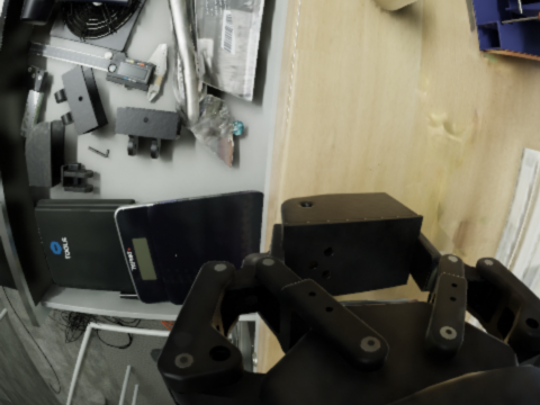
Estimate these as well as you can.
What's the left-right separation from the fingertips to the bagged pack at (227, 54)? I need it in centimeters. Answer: left by 10.5
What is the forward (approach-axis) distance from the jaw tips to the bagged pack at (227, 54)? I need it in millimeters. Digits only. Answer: 175
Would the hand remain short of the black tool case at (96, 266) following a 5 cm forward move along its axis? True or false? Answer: True
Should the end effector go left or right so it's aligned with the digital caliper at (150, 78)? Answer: left
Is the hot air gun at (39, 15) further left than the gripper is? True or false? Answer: True
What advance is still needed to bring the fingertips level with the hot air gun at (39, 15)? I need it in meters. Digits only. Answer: 0.106
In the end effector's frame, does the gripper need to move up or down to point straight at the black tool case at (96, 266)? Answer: down
